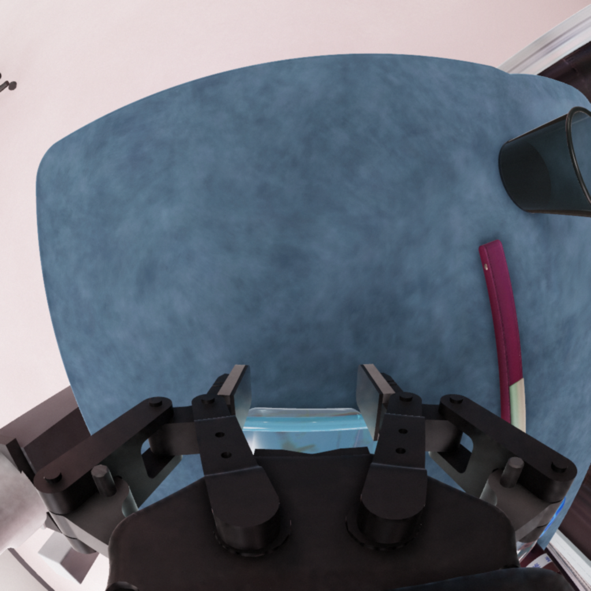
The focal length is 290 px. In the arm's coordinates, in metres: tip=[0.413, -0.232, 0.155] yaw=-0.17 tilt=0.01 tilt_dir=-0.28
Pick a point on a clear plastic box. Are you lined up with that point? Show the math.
Clear plastic box: at (309, 411)
Where the gripper would land: (300, 342)
Error right in the image ≈ 0.007 m
Error up in the image ≈ -0.054 m
Image right, in the arm's axes = (cos(yaw), sin(yaw)) = (cos(-0.17), sin(-0.17)) = (0.986, -0.169)
Image up, in the arm's axes = (-sin(yaw), cos(yaw)) = (0.169, 0.986)
Move = error right · image right + error up · image up = 0.007 · (0.986, -0.169) + (-0.054) · (0.169, 0.986) = (-0.002, -0.054) m
Goal = tip + move = (0.413, -0.232) + (-0.002, -0.054) = (0.411, -0.286) m
Distance to move = √((-0.002)² + (-0.054)²) = 0.054 m
Lined up (within 0.02 m)? 0.054 ≥ 0.02, so no
